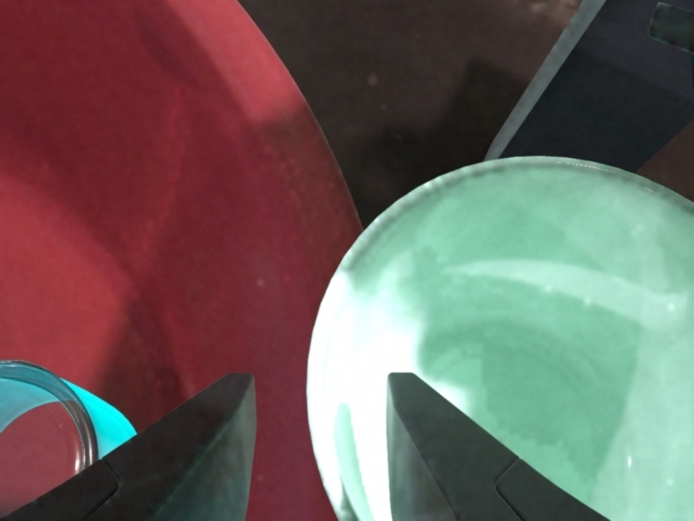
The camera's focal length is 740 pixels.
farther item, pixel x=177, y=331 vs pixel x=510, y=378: Pixel x=177, y=331
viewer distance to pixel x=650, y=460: 0.15 m
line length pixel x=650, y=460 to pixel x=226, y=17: 0.15 m
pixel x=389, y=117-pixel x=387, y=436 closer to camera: Pixel x=387, y=436
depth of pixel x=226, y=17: 0.20 m
